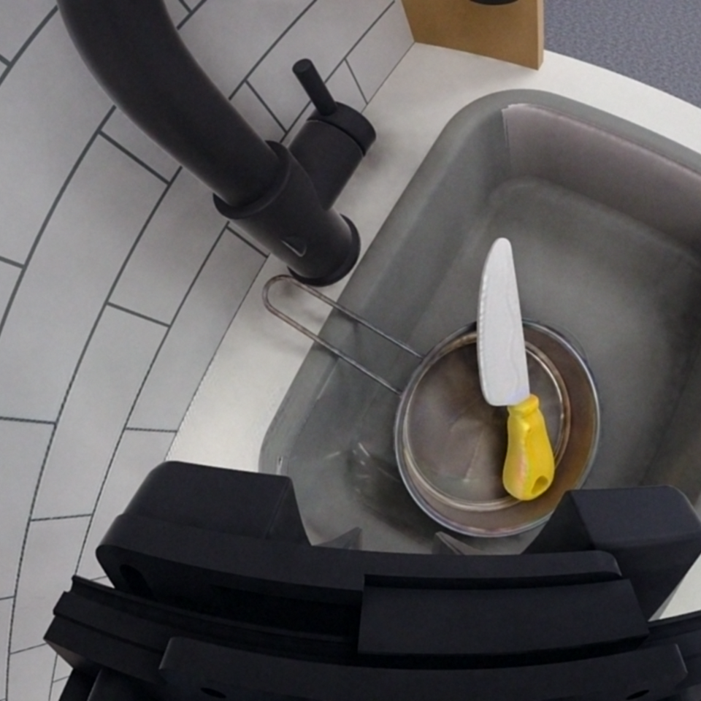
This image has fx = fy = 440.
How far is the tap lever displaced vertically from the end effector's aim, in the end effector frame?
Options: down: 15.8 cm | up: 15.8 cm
up: 15.8 cm
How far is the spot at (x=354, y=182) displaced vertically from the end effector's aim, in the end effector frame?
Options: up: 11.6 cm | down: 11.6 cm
up: 11.6 cm
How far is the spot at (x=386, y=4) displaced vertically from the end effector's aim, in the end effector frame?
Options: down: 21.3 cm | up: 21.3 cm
up: 21.3 cm
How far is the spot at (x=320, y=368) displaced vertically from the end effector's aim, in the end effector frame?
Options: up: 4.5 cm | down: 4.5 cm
up: 4.5 cm
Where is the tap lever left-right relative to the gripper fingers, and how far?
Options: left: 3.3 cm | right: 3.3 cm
left: 3.3 cm
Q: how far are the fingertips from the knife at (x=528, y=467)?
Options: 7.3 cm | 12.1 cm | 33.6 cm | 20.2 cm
7.3 cm
